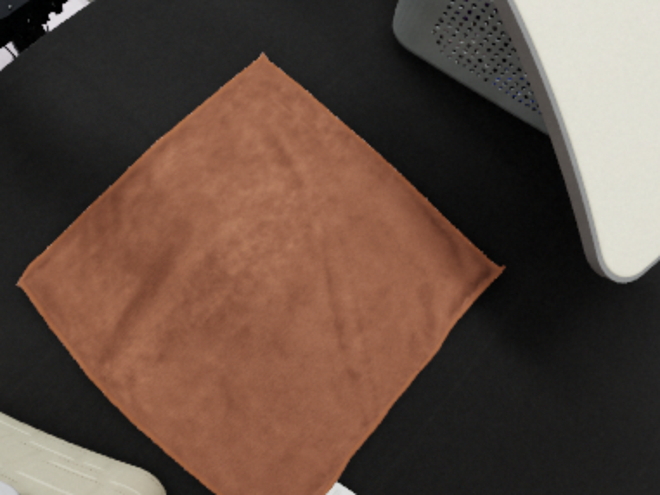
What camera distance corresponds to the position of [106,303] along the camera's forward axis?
33.7 cm

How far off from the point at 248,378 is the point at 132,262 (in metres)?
0.144

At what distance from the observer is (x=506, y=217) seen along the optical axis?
45.1 cm

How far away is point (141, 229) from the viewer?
0.359 metres

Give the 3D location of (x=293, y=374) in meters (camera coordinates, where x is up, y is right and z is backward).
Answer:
(-0.111, -0.032, -0.359)

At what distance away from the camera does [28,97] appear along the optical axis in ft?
1.187

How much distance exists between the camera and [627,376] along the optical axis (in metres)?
0.443

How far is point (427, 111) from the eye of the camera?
0.461m

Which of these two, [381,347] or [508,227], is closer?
[381,347]

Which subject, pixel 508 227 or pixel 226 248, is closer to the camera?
pixel 226 248

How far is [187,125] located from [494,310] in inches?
14.29

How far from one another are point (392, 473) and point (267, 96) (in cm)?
39.1

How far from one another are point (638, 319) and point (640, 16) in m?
0.406

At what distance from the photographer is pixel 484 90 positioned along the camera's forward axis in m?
0.462

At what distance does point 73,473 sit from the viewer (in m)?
0.229

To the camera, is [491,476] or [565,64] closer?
[565,64]

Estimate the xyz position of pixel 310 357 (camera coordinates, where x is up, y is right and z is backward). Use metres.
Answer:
(-0.096, -0.017, -0.366)
